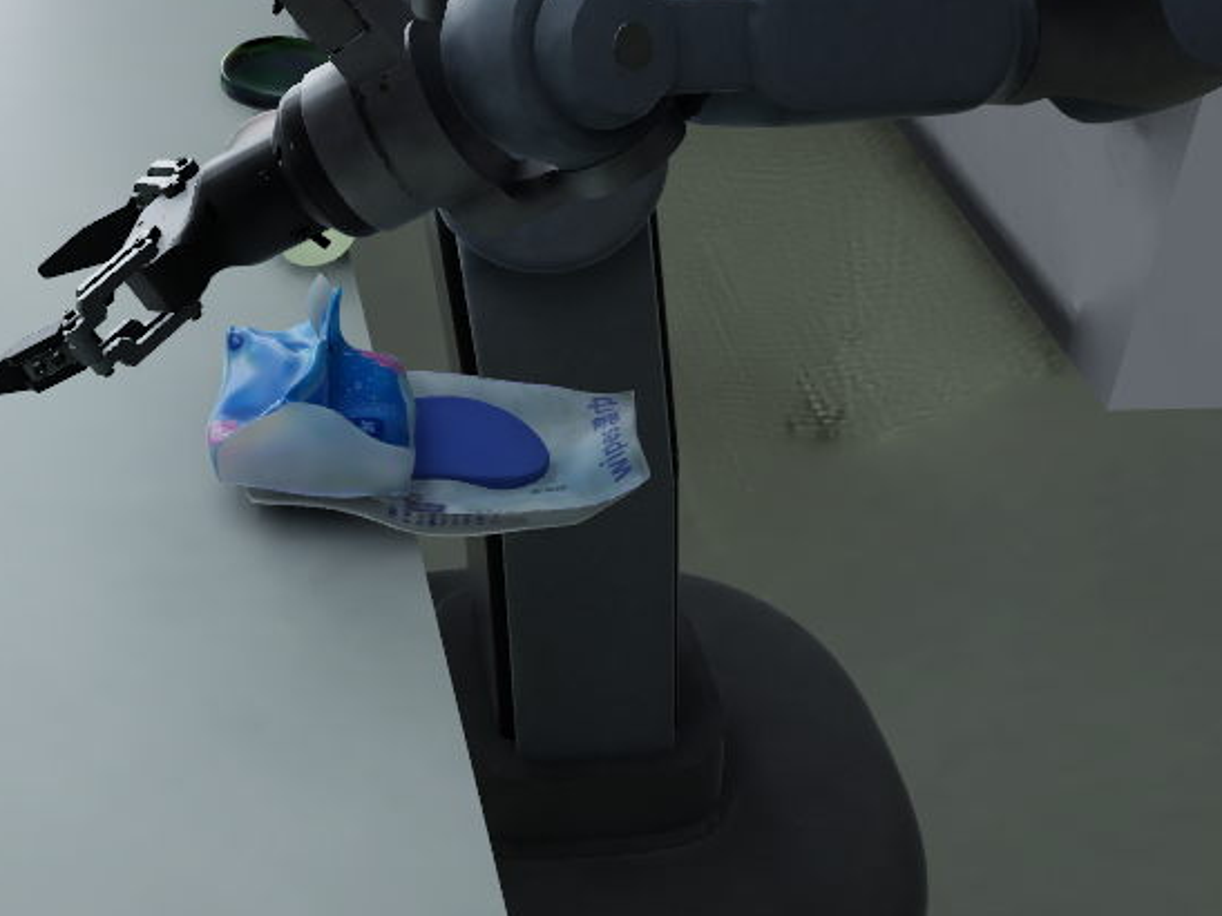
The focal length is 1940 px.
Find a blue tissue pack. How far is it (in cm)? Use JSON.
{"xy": [269, 398], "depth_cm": 101.6}
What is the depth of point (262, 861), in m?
0.827
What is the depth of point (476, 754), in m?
1.449
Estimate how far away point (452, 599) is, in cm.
159.2
